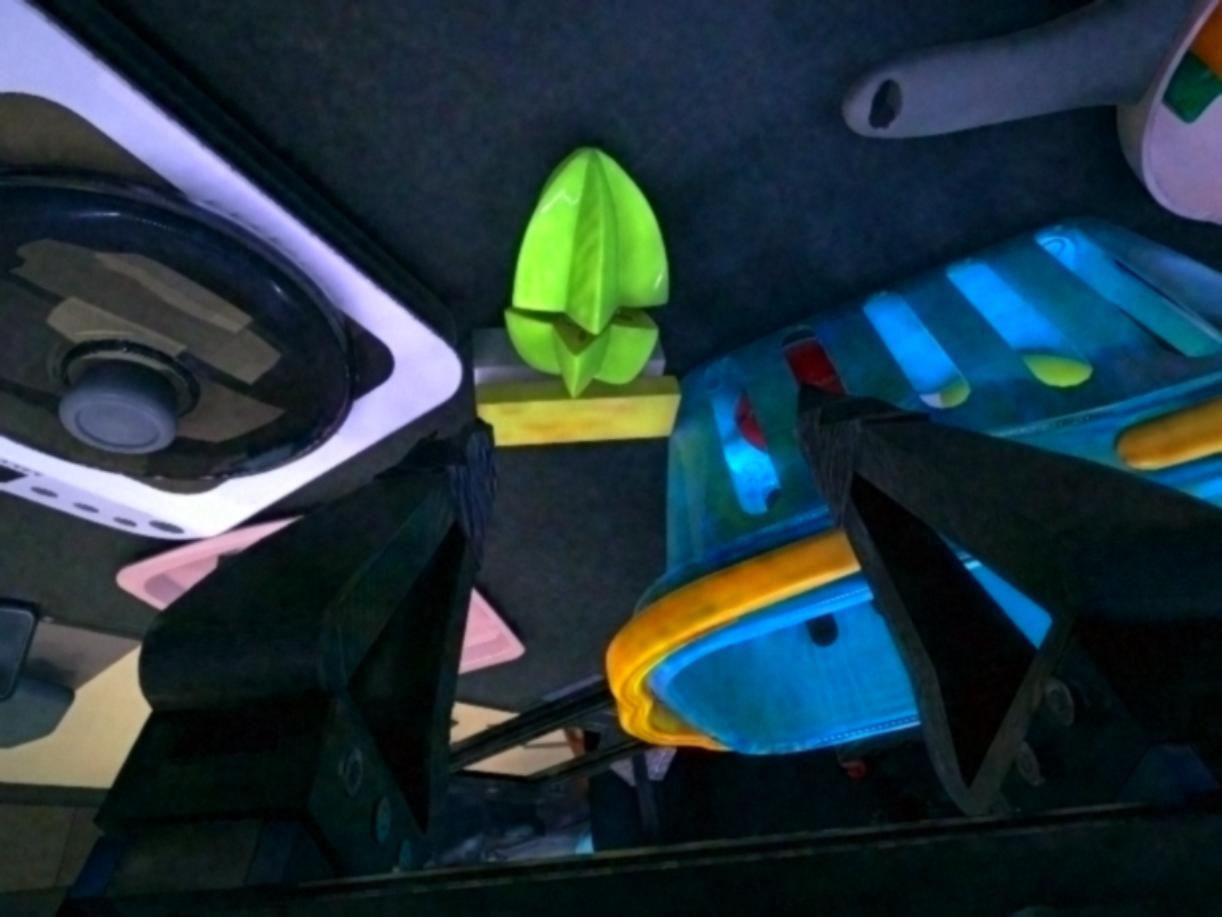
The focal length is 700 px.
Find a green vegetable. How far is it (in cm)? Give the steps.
Position in the image: (600, 249)
Endpoints: (577, 323), (627, 175)
Apparent size = √((627 - 577)² + (323 - 175)²) = 156 px
Real size ≈ 4.4 cm
Depth = focal length × real size / apparent size = 700 × 4.4 / 156 = 19.7 cm
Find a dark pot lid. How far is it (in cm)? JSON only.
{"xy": [107, 344], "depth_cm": 18.3}
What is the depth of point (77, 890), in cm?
6.2
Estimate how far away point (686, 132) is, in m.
0.21
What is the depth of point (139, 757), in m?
0.07
